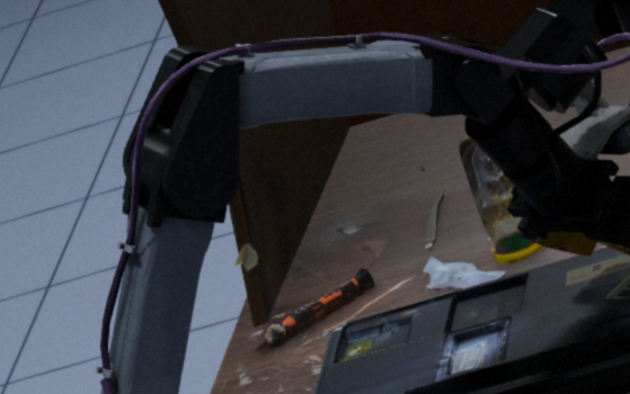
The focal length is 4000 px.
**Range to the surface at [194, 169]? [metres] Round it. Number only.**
3.2

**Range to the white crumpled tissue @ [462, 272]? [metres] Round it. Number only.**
3.7

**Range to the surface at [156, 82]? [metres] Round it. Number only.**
3.2

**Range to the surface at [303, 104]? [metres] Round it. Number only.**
3.2

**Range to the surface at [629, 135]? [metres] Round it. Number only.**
3.4

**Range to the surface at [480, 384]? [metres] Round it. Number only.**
3.4

